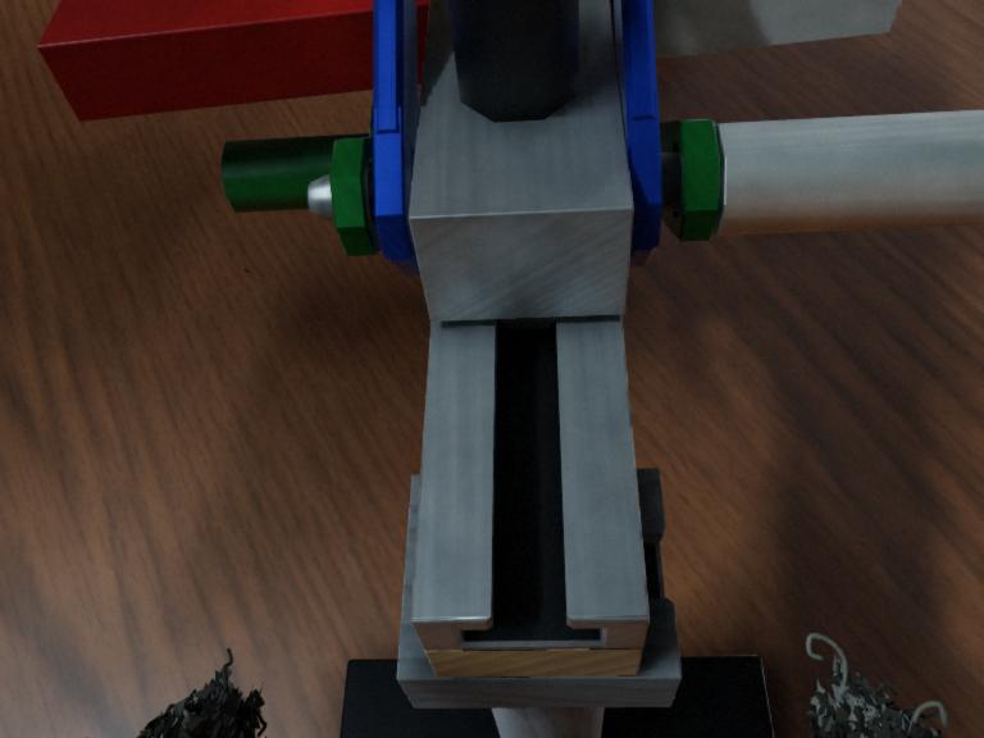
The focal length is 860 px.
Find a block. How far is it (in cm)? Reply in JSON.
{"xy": [528, 94], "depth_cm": 9.7}
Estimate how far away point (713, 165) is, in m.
0.097
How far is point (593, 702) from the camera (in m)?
0.110
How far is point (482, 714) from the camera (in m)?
0.201
